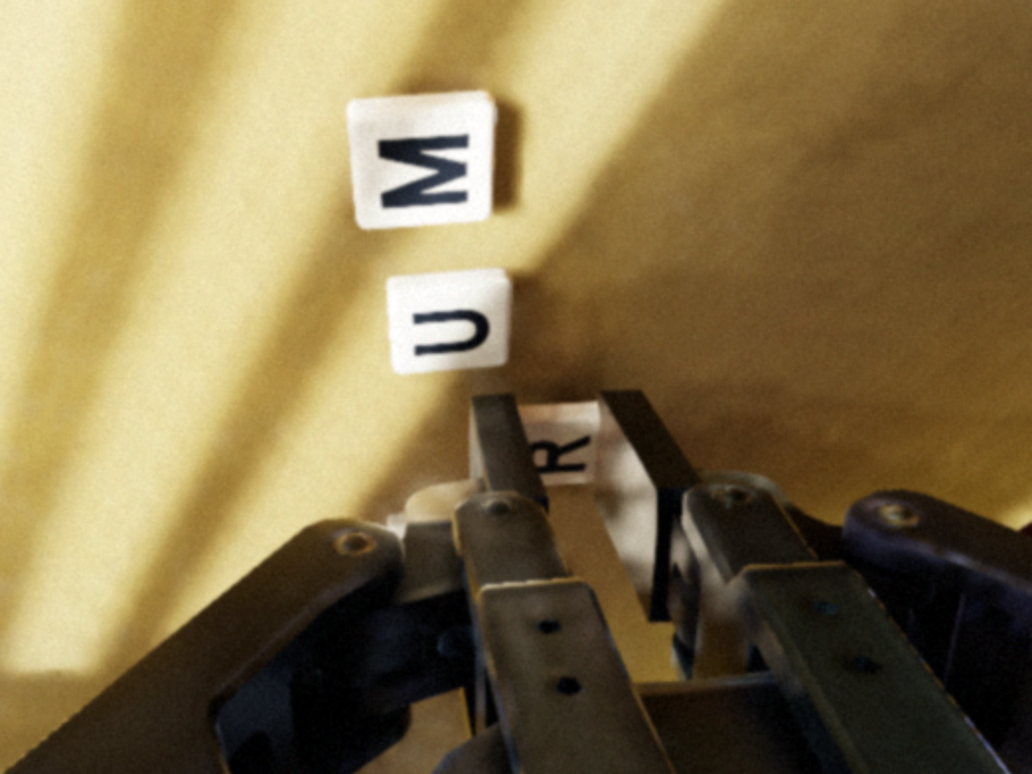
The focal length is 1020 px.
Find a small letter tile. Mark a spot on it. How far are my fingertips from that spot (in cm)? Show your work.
Where the fingertips would meet: at (555, 448), depth ≈ 17.3 cm
Small letter tile: at (437, 332), depth ≈ 15.8 cm
Forward = object depth - fingertip depth = 15.8 - 17.3 = -1.5 cm
Right of the fingertips ≈ -2.0 cm
Down from the fingertips ≈ -1.8 cm
Straight-line distance = sqrt(forward^2 + right^2 + down^2) = sqrt((-1.5)^2 + (-2.0)^2 + (-1.8)^2) = 3.1 cm
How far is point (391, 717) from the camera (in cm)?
12.6
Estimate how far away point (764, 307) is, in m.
0.17
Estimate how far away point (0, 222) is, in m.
0.14
